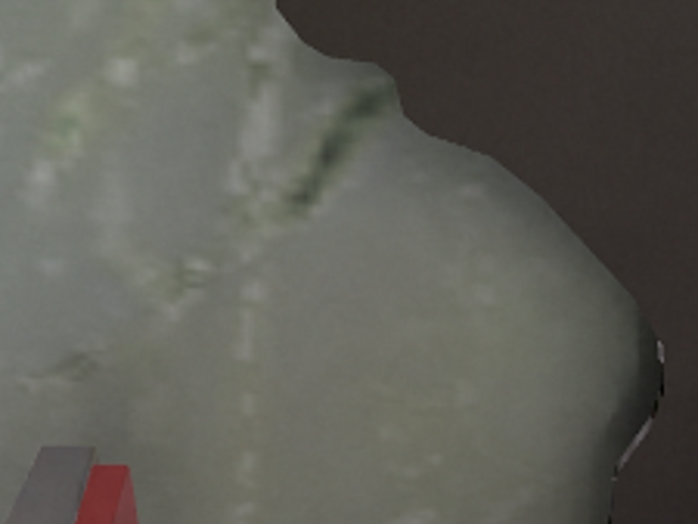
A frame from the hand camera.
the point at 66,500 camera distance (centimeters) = 12.3
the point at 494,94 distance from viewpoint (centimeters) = 14.0
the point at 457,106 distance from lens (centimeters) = 14.1
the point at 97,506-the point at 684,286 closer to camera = point at 97,506
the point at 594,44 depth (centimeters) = 13.6
